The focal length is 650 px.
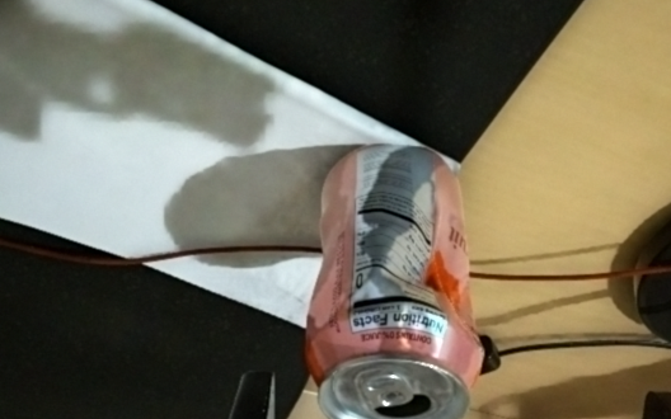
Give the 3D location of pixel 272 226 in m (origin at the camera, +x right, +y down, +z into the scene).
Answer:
(-0.033, 0.009, 0.339)

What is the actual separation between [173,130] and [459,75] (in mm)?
130

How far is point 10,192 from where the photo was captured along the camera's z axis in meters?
0.318

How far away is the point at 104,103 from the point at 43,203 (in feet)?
0.234

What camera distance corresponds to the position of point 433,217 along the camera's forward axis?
10.42 inches

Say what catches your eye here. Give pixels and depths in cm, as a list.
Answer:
- black desk lamp cord [526, 348]: 39.7 cm
- pink can [412, 359]: 21.1 cm
- thin red cable [99, 262]: 34.5 cm

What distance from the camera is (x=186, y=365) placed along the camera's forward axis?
1.296 ft

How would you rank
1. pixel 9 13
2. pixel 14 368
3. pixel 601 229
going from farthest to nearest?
pixel 14 368 > pixel 601 229 > pixel 9 13

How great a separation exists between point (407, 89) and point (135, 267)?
183 millimetres

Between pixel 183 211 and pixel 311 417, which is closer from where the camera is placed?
pixel 183 211

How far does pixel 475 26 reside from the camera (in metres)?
0.265

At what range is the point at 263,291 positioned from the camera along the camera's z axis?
36.4cm

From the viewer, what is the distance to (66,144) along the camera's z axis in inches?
11.96

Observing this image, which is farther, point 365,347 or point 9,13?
point 9,13

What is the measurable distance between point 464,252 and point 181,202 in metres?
0.143

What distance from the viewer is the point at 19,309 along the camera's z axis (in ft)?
1.207

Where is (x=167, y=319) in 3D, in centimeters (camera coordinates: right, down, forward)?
(-9.9, 6.5, 38.3)

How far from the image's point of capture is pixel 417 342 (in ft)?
0.707
